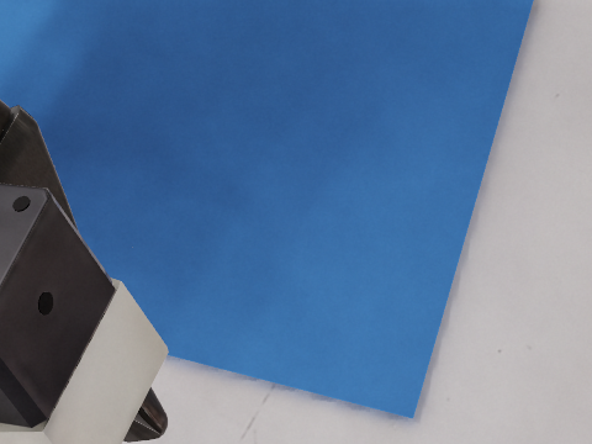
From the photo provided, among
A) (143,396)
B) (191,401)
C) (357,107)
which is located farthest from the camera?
(357,107)

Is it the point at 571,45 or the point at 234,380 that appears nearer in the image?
the point at 234,380

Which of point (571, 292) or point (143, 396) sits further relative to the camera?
point (571, 292)

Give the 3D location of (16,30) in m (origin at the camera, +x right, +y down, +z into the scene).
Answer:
(-0.085, -0.058, 0.910)

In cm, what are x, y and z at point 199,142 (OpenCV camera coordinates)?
(-2.9, -2.4, 89.1)

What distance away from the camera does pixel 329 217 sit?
87.9 cm

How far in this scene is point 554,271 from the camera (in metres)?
0.875

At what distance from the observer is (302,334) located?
856 mm

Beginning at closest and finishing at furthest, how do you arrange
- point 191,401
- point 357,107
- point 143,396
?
point 143,396 < point 191,401 < point 357,107

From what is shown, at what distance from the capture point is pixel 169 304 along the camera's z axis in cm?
85.9

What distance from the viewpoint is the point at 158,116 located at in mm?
895

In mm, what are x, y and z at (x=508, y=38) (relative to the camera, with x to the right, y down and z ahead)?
(65, -56, 918)

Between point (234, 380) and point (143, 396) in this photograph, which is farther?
point (234, 380)

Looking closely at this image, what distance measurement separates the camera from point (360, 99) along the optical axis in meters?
0.903

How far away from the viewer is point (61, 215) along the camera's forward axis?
1.552 feet

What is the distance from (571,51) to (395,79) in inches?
2.24

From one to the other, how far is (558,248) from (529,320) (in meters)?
0.027

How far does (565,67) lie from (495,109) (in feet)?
0.095

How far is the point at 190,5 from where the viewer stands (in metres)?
0.919

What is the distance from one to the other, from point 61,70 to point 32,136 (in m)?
0.334

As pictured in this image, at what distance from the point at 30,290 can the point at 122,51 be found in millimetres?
444

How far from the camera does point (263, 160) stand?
34.98 inches

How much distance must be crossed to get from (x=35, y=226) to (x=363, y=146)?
0.430 metres
